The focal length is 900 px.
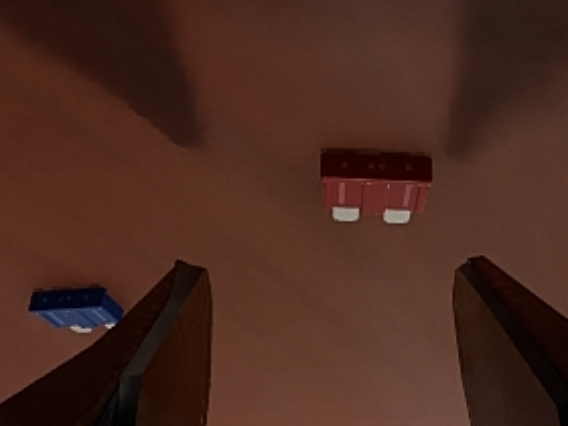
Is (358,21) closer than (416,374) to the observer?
Yes

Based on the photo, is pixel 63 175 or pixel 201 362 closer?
pixel 201 362

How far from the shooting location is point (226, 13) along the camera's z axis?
0.128 metres

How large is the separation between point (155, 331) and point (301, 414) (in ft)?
0.623

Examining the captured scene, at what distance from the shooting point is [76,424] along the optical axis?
0.088 meters

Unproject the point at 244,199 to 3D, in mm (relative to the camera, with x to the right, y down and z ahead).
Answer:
(-8, -3, 176)

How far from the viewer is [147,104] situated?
149 millimetres

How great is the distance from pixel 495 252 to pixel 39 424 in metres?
0.121

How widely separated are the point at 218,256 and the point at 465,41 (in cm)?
8.7

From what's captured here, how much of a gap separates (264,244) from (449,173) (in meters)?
0.047

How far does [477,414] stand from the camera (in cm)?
13.5

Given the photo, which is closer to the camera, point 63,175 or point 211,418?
point 63,175

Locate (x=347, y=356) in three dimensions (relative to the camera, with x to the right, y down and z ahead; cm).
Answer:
(1.7, 3.8, 24.6)

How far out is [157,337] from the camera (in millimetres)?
109

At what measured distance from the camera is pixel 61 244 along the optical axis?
0.198m

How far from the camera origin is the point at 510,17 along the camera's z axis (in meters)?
0.125

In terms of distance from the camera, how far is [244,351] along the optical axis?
0.816 feet
